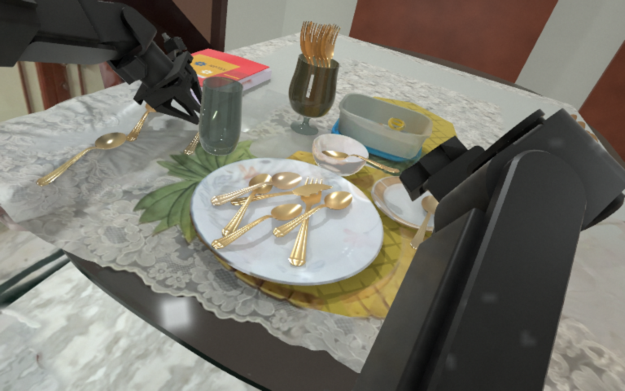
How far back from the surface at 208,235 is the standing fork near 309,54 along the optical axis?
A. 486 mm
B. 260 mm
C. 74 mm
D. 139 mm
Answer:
B
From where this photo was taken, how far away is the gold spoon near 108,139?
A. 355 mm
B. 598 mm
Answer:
B
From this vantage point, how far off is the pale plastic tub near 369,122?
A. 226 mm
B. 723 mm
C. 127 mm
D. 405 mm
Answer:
B
